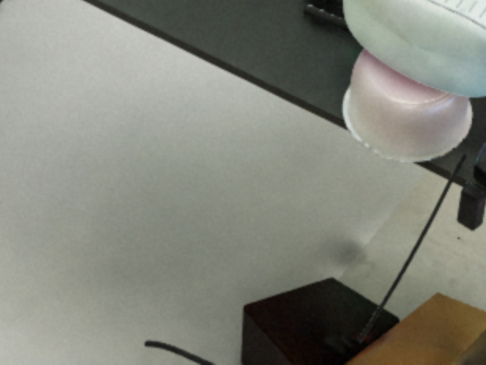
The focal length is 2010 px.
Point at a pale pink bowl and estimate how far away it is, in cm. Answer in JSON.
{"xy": [398, 112], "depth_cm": 176.7}
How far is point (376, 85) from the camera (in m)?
1.776
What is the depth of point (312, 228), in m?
2.619
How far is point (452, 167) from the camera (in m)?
1.801
